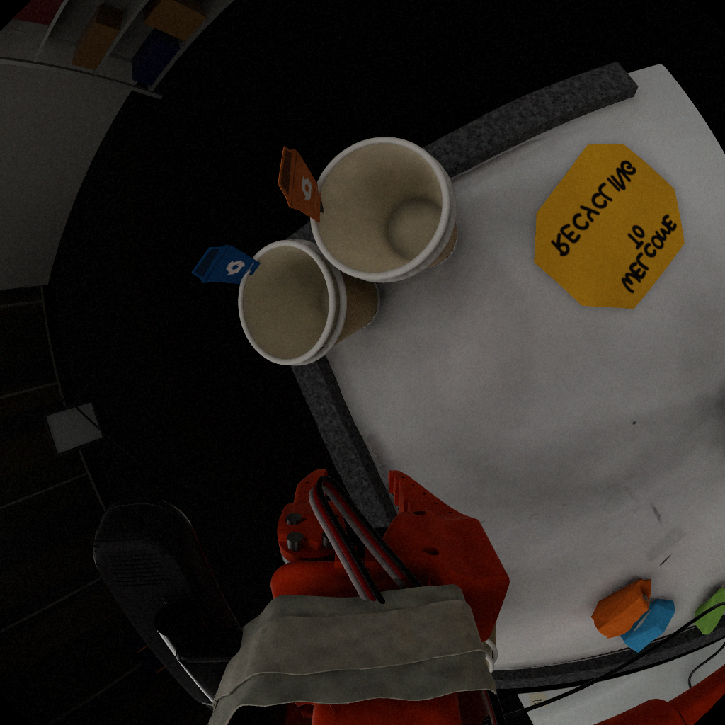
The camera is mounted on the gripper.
Please report the distance between the lens and the point at (607, 84).
A. 9.3in B. 5.7in
B

how far away is the orange crumpled paper at (629, 600) from the camera in this shot
A. 12.0in B. 19.7in C. 7.3in D. 4.5in
C

If I'm looking through this camera, how far away is the yellow welcome sign at (618, 255)?
A. 1.1in B. 4.0in C. 7.4in D. 2.1in
C

depth from camera for the paper cup at (386, 183)
A. 2.7in B. 1.6in C. 8.1in D. 4.7in
C

what is distance of the point at (410, 99) to the camera
A. 49.8in B. 23.4in C. 16.1in D. 34.2in
D

For this image, determine the depth of the point at (204, 610).
A. 1.3in B. 2.7in
B

Give me the depth of the point at (338, 507).
A. 3.0in B. 1.9in C. 4.7in D. 1.2in
A

Please determine how far apart the orange crumpled paper at (629, 600) and the point at (584, 84) are.
A. 10.1in B. 17.2in
B

